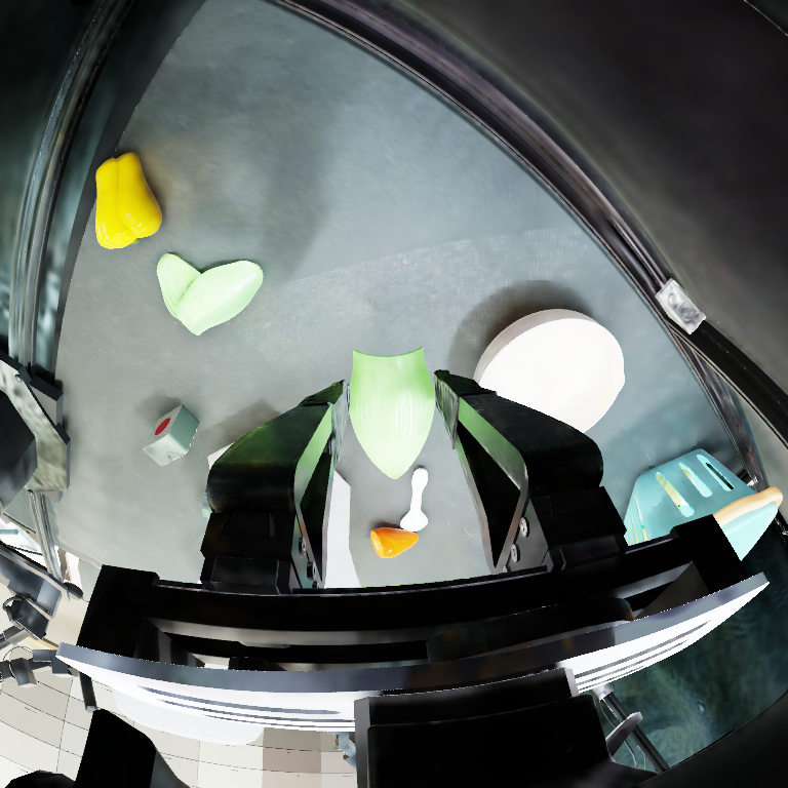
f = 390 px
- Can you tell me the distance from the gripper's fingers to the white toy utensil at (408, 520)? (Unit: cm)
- 26.2cm away.
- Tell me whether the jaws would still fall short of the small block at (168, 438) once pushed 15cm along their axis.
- no
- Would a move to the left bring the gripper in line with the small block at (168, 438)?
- yes
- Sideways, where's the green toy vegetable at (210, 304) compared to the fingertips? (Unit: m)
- 0.108m to the left, approximately.
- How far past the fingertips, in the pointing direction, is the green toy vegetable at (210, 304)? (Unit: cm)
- That'd be 9.3cm.
